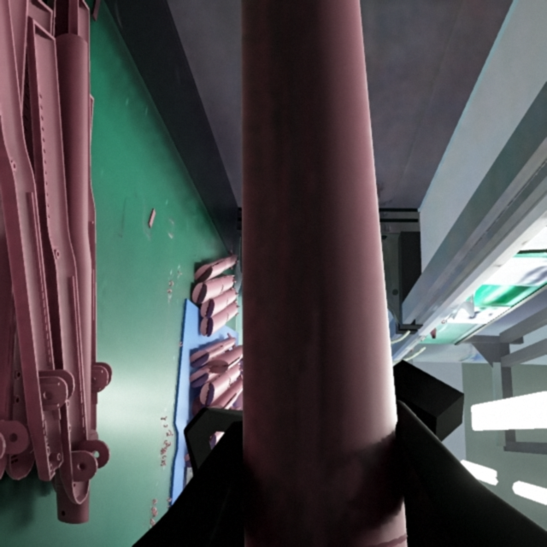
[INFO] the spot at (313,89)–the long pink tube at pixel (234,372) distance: 872 millimetres.
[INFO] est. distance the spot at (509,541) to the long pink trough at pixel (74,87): 358 millimetres.
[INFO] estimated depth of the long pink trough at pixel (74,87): 361 millimetres.
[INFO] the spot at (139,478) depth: 590 millimetres.
